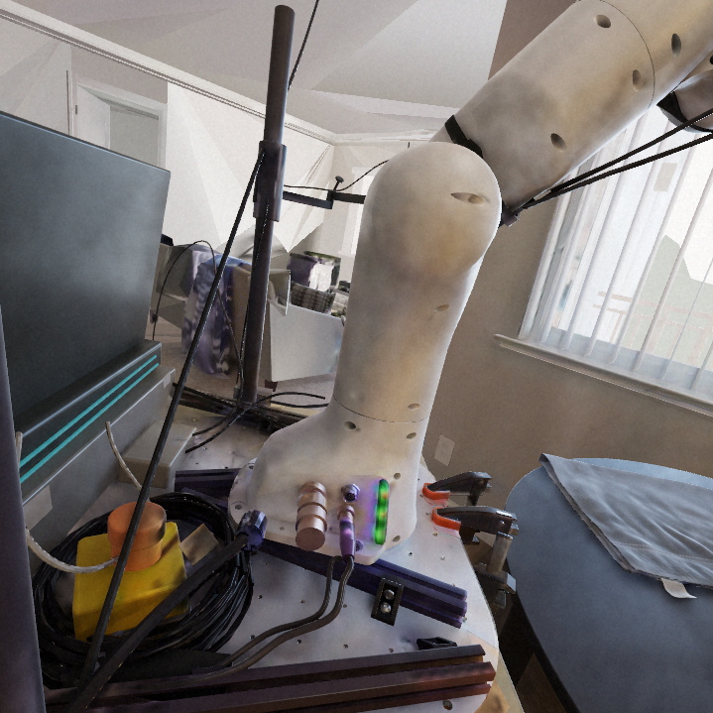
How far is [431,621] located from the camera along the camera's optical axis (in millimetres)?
394

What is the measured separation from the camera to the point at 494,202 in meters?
0.29

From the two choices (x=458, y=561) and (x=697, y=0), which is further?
(x=458, y=561)

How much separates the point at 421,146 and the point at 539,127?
118mm

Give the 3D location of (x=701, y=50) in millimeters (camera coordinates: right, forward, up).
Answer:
(268, 331, 238)

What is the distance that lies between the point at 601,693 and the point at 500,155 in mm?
555

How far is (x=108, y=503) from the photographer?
45.9 cm

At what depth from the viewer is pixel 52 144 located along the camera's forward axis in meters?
0.33

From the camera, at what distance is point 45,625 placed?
0.29 meters

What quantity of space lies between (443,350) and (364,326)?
8.4cm

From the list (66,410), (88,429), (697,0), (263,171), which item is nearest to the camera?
(697,0)

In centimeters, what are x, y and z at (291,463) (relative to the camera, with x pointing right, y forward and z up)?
(-6.8, 42.6, -11.1)

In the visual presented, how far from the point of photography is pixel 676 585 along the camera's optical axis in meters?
0.61

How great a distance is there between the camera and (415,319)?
36.3 cm

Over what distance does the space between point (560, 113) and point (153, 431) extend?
0.57m

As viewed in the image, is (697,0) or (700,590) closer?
(697,0)

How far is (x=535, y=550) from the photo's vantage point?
63.6 cm
